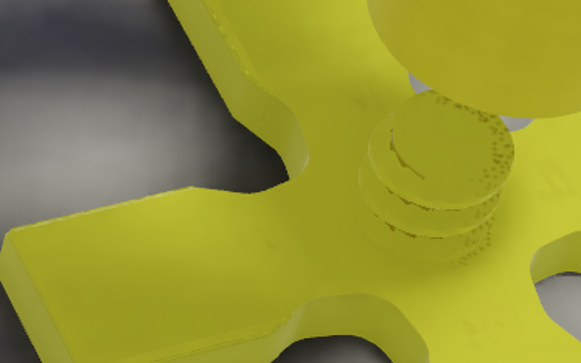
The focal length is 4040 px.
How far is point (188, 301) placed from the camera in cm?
60.9

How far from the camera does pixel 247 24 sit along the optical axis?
64.7cm

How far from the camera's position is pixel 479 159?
617mm

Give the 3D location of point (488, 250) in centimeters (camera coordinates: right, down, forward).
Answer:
(3.1, 1.1, 62.9)

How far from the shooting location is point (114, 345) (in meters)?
0.601

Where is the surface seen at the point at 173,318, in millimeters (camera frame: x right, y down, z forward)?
(-18, 21, 606)

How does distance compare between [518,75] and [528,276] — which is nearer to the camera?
[518,75]

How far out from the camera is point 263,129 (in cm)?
64.7

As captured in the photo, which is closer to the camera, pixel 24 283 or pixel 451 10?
pixel 451 10

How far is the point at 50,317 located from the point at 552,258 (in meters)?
0.085

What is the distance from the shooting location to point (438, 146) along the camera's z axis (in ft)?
2.024

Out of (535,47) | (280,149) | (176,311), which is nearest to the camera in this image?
(535,47)

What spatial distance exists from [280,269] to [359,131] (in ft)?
0.107

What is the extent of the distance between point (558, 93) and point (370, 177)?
52 mm

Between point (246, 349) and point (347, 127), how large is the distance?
0.047 meters

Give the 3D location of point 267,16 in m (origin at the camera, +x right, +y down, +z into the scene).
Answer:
(-0.004, -0.027, 0.649)

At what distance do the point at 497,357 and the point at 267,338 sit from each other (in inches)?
1.40

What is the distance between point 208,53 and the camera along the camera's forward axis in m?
0.652

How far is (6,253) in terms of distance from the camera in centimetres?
61.3

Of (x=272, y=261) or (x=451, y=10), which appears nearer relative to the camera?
(x=451, y=10)

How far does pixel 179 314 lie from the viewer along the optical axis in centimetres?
60.7

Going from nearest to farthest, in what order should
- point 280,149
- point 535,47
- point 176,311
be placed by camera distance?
1. point 535,47
2. point 176,311
3. point 280,149

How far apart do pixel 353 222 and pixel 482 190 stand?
0.024m
